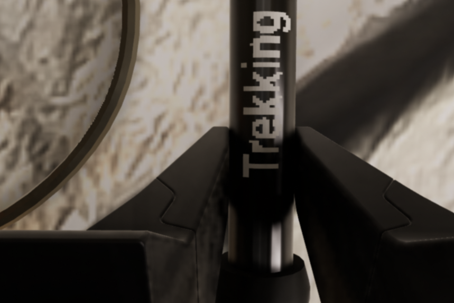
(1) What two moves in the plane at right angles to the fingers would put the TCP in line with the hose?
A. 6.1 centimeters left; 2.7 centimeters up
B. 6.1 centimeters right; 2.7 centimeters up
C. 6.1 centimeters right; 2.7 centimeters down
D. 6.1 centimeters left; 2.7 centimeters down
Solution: D
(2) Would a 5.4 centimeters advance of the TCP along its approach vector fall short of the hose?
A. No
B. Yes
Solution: A
